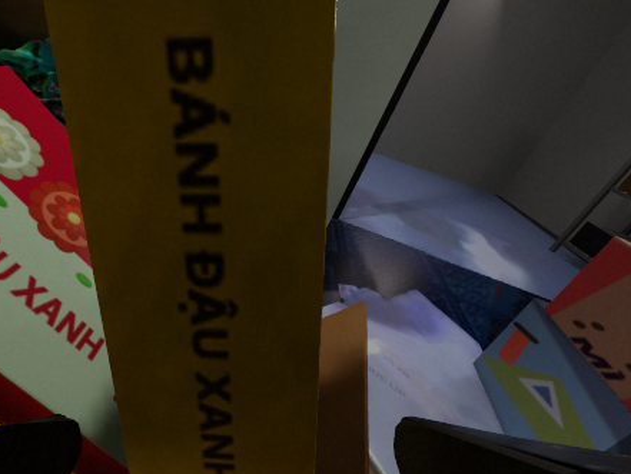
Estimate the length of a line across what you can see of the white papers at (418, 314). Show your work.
True size ≈ 46.9 cm
Edges: (339, 283), (469, 335)
Size in pixels = √((469 - 339)² + (335 - 283)²) = 140 px
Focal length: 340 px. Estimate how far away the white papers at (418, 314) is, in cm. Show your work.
Distance from the camera = focal length × true size / size in pixels = 340 × 46.9 / 140 = 113.9 cm
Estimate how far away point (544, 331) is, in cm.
83.6
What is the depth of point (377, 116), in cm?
81.8
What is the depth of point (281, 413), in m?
0.084
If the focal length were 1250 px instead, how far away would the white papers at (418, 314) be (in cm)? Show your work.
Distance from the camera = focal length × true size / size in pixels = 1250 × 46.9 / 140 = 418.8 cm
